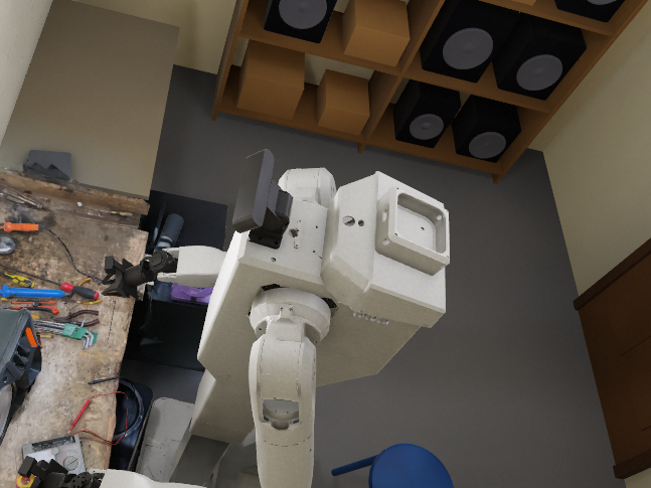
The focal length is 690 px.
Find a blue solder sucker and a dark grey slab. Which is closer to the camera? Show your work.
Blue solder sucker: pixel (13, 291), depth ≈ 206.7 cm
Dark grey slab: pixel (39, 165), depth ≈ 232.1 cm
Comparison: 206.7 < 232.1
Closer: blue solder sucker
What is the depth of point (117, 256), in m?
2.247
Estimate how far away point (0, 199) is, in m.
2.271
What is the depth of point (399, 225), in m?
1.258
